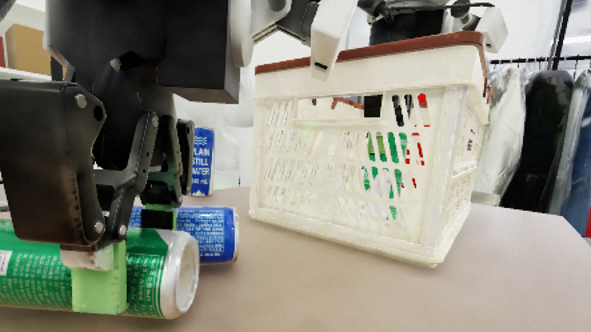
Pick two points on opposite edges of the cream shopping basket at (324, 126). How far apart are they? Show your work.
Physical size: about 20.9 cm
Edges: (367, 251), (374, 45)
Apparent size = sqrt((374 - 367)^2 + (251 - 45)^2) = 206 px
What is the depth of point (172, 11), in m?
0.127
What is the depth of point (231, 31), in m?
0.134
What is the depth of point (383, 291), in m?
0.224
